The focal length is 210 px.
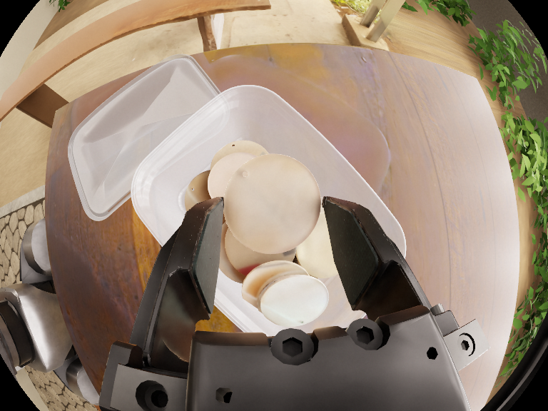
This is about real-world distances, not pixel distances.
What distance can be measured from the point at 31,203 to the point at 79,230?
1.567m

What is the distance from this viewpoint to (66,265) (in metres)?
0.149

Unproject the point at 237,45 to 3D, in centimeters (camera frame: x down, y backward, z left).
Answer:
(-94.0, -100.4, 21.6)

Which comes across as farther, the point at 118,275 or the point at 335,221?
the point at 118,275

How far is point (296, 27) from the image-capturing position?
3.469ft

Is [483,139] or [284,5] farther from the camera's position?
[284,5]

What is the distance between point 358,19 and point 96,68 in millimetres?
1869

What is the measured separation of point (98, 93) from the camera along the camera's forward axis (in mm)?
171

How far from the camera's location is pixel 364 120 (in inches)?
7.55

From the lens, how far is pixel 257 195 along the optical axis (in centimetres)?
10.1

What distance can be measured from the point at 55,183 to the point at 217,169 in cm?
21.1

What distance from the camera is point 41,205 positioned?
79.1 centimetres

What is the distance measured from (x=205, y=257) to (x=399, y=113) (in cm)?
24.3

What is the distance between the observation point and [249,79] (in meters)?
0.186

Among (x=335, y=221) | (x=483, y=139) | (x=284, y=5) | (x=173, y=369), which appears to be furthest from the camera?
(x=284, y=5)

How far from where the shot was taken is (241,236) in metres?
0.102

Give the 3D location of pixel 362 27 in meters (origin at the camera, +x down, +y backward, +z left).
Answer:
(-1.204, -1.013, -0.596)
